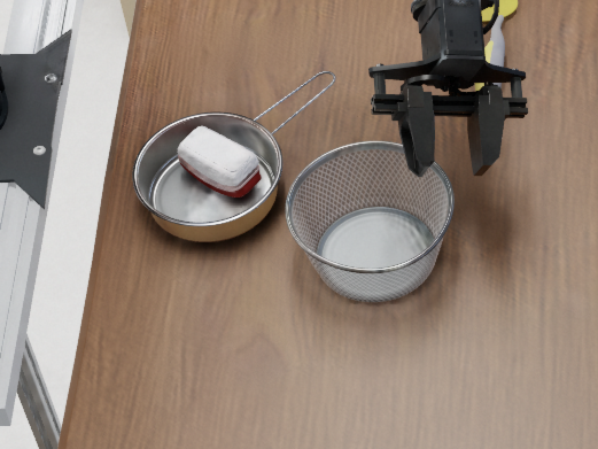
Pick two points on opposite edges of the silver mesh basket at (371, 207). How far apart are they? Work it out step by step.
True span ≈ 11.0 cm
Opposite edges: (337, 292), (393, 142)
Span in the image = √((393 − 337)² + (292 − 142)²) = 160 px
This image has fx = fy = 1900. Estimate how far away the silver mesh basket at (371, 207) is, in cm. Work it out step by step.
Distance = focal length × true span / span in the image = 1900 × 11.0 / 160 = 130.6 cm
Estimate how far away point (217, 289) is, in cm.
128.3
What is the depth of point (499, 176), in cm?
132.6
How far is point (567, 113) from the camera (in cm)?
135.7
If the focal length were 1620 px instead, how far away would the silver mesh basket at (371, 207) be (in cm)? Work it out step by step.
Distance = focal length × true span / span in the image = 1620 × 11.0 / 160 = 111.4 cm
